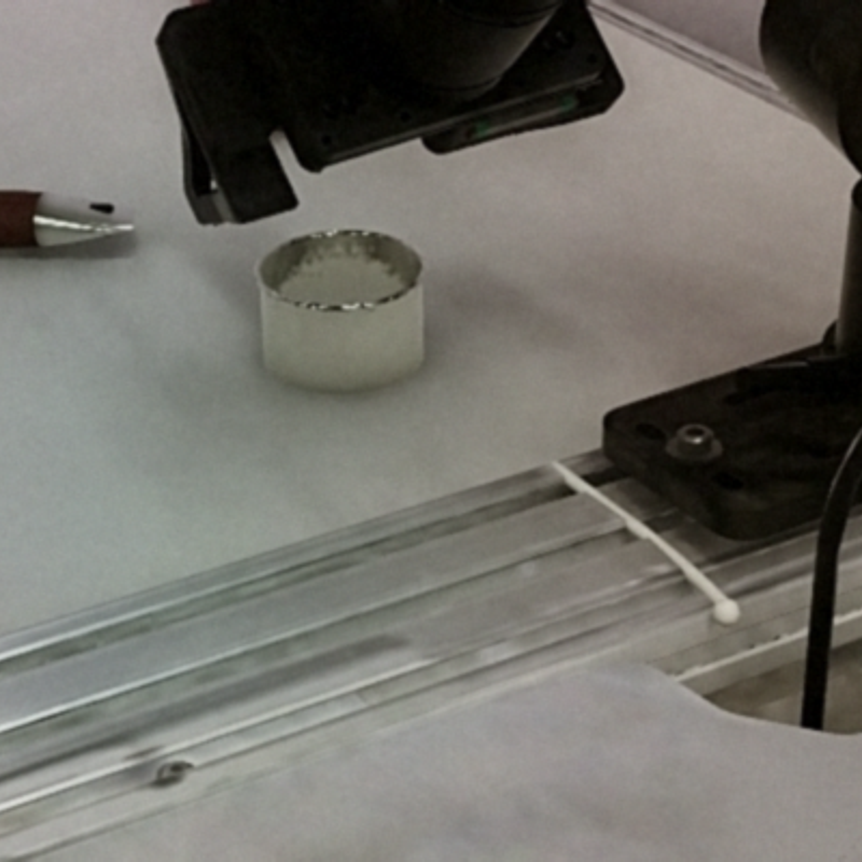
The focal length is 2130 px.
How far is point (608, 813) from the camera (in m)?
0.528
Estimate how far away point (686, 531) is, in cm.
62.7
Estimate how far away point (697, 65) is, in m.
0.993
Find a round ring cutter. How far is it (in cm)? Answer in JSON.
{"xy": [358, 296], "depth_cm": 77.2}
